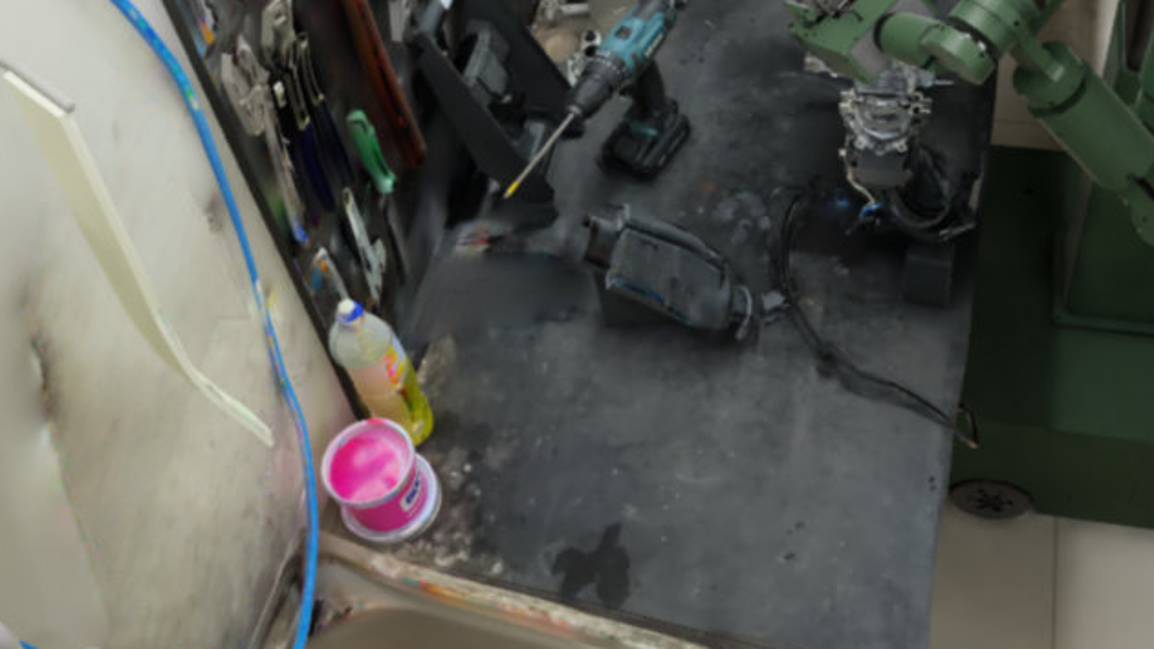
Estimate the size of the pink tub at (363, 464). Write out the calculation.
True span ≈ 12.4 cm
Opposite edges: (344, 429), (413, 533)
Span in pixels = √((413 - 344)² + (533 - 429)²) = 125 px
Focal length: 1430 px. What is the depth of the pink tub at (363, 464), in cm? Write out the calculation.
Depth = focal length · true span / span in pixels = 1430 · 12.4 / 125 = 141.9 cm
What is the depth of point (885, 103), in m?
1.491
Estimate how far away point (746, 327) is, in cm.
150.6
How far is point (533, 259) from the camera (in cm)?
164.4
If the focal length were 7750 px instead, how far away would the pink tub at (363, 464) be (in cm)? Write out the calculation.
Depth = focal length · true span / span in pixels = 7750 · 12.4 / 125 = 768.8 cm
